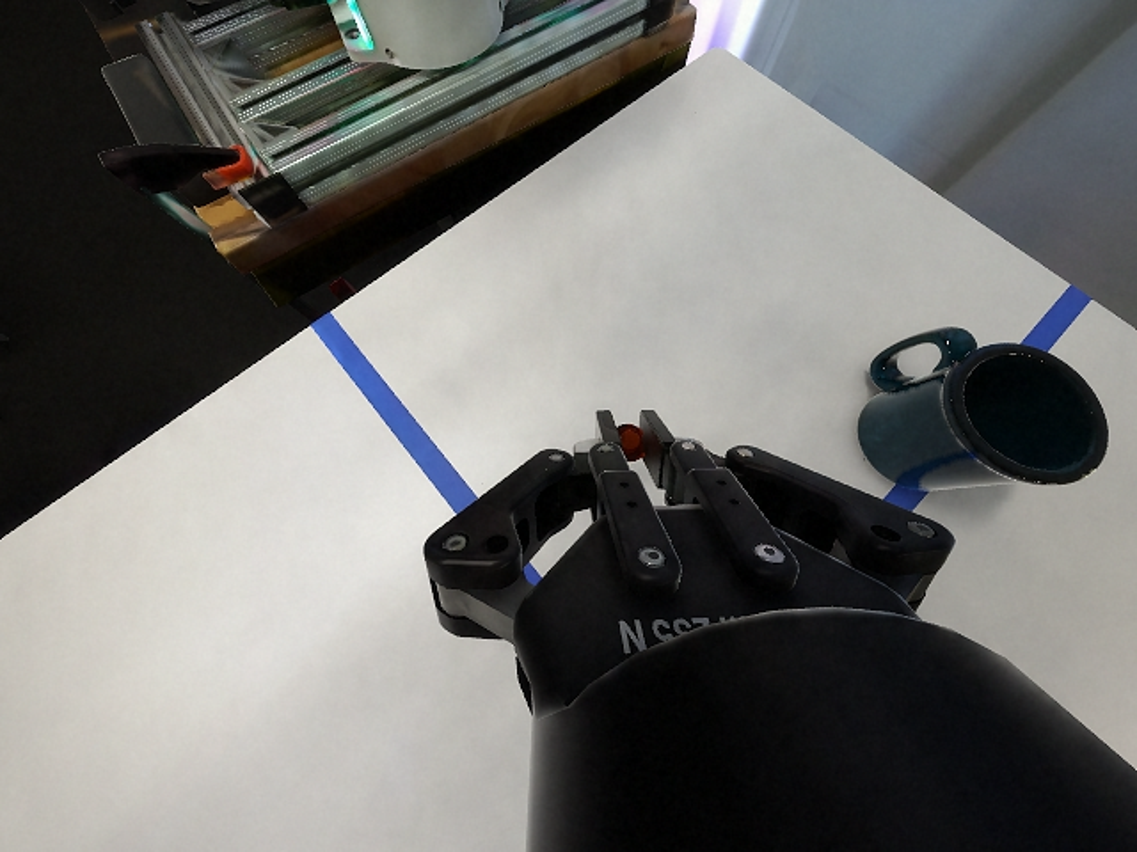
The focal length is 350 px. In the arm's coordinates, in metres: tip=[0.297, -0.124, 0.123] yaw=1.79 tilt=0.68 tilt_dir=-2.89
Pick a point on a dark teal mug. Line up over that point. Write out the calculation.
Dark teal mug: pixel (933, 428)
Spot straight below the gripper: (598, 469)
Offset right in the picture ≈ 0.242 m
Offset up in the picture ≈ 0.015 m
Picture right, in the arm's axes = (cos(yaw), sin(yaw)) = (cos(1.79), sin(1.79)) = (-0.217, 0.976)
Picture up, in the arm's axes = (-sin(yaw), cos(yaw)) = (-0.976, -0.217)
Move = offset right · picture right + offset up · picture up = 0.242 · (-0.217, 0.976) + 0.015 · (-0.976, -0.217) = (-0.067, 0.233) m
New position = tip + move = (0.297, -0.124) + (-0.067, 0.233) = (0.230, 0.109) m
Distance to move = √((-0.067)² + 0.233²) = 0.242 m
Lined up already (within 0.02 m)? 0.242 ≥ 0.02, so no
